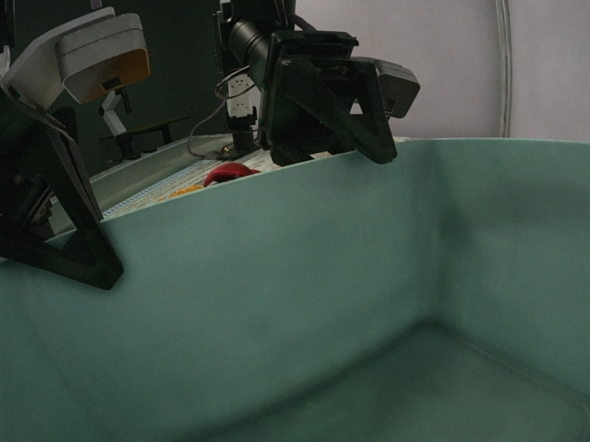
What is the distance between the spot at (450, 254) and the spot at (275, 305), measured point to point (millimeters)? Return JSON.
=> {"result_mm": 127}
How far from the camera would you say the spot at (275, 305) is (millimeters)? Return JSON.
=> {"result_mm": 158}
Please tell me the depth of the spot at (450, 254) as seen from the camera. Use millimeters. Return JSON.
=> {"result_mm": 182}
Camera-to-spot at (314, 67) range (millimeters)? Return JSON.
=> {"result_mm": 152}
Is the spot at (197, 346) out past 200 millimeters from the camera? Return JSON.
=> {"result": false}
Relative to the camera, is the spot at (120, 309) nearer than the spot at (396, 211)? Return JSON.
=> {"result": true}
